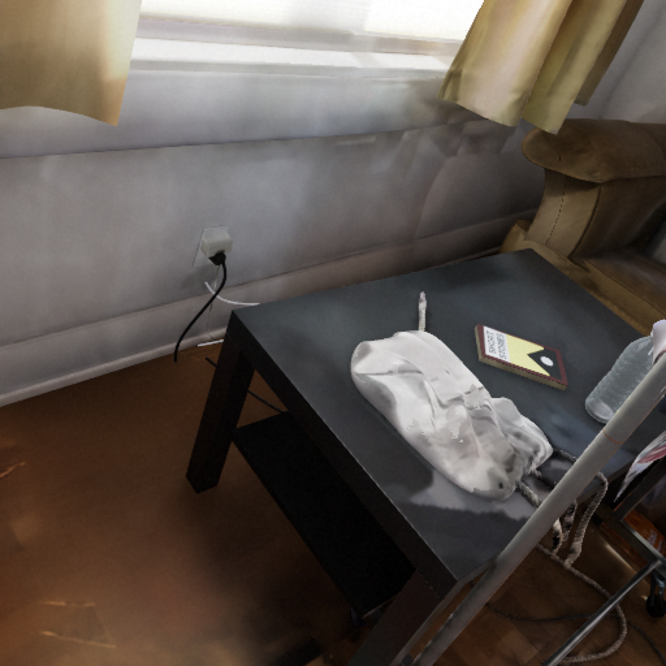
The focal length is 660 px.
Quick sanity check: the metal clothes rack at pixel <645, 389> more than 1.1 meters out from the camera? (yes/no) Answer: no
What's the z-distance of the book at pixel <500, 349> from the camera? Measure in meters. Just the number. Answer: 1.2
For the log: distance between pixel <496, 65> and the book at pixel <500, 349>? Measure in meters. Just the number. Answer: 0.6
